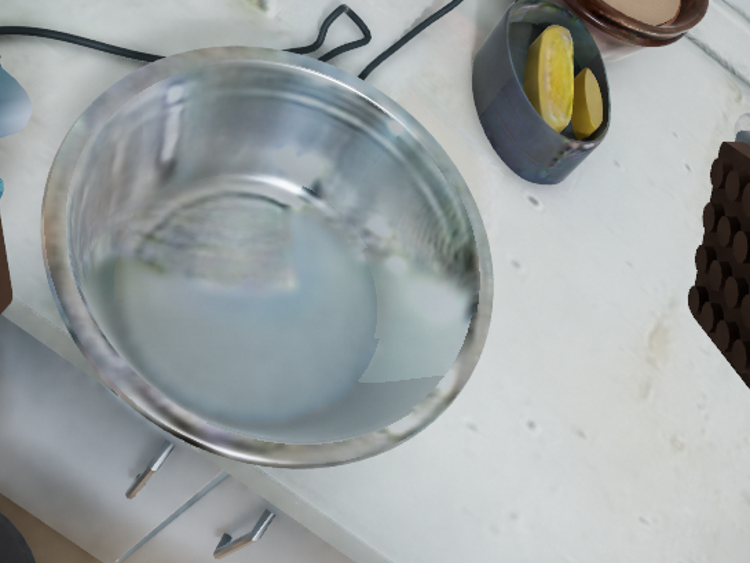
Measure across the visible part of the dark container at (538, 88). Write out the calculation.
Physical span ≈ 12.3 cm
Opposite edges: (487, 37), (597, 147)
Apparent span = sqrt((597 - 487)^2 + (147 - 37)^2) = 156 px
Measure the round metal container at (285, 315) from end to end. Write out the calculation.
Physical span ≈ 24.0 cm
Opposite edges: (56, 151), (477, 362)
Apparent span = sqrt((477 - 56)^2 + (362 - 151)^2) = 471 px
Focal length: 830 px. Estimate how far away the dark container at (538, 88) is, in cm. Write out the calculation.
Depth = focal length * physical span / apparent span = 830 * 12.3 / 156 = 65.4 cm
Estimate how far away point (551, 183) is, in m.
0.64
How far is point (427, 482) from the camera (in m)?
0.49
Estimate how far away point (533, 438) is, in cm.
53.6
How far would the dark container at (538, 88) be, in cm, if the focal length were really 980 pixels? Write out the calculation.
Depth = focal length * physical span / apparent span = 980 * 12.3 / 156 = 77.3 cm
